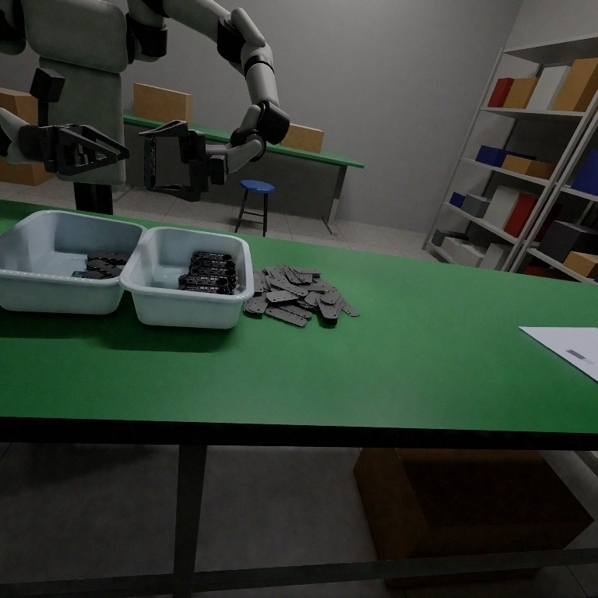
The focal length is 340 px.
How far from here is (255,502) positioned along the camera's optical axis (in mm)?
1102

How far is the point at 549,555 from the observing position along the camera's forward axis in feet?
3.077

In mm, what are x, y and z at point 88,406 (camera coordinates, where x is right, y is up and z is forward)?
(-257, -132, 419)

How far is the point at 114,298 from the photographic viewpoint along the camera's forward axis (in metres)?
0.563

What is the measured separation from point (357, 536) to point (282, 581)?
383 mm

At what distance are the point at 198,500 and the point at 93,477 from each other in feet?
2.384

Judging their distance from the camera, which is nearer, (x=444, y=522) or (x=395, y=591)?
(x=444, y=522)

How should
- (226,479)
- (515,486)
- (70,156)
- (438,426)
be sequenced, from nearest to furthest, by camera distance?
(438,426) < (70,156) < (515,486) < (226,479)

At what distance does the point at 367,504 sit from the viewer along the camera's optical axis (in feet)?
3.717

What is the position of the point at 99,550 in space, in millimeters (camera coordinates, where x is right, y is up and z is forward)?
(-530, -669, 913)

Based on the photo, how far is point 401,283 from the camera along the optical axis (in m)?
0.955

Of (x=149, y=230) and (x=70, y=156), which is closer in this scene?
(x=70, y=156)

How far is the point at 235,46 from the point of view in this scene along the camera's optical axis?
76.2 cm

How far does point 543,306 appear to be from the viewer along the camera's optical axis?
3.339ft

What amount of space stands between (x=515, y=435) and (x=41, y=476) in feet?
4.169

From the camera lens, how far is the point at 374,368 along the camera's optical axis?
0.597 meters

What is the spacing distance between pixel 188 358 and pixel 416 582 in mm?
982
